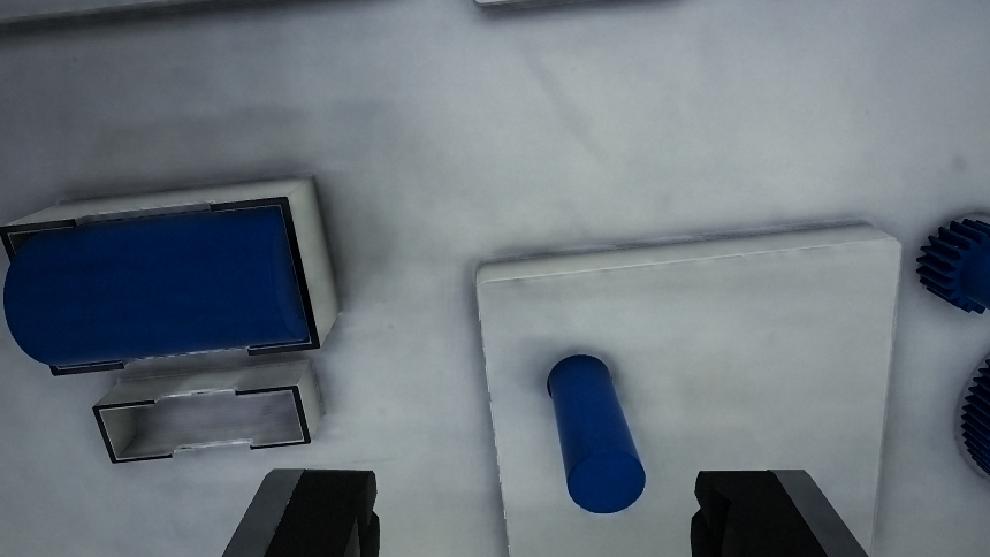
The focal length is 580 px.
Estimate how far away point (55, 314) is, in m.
0.123
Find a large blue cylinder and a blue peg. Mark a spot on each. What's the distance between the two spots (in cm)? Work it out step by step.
Large blue cylinder: pixel (96, 281), depth ≈ 12.3 cm
Blue peg: pixel (585, 398), depth ≈ 13.3 cm
Gap across the image ≈ 10.8 cm
Depth gap = 13.3 - 12.3 = 1.0 cm
Distance = √(gap across the image² + depth gap²) = √(10.8² + 1.0²) = 10.8 cm
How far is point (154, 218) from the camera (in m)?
0.135
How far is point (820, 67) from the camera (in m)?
0.143
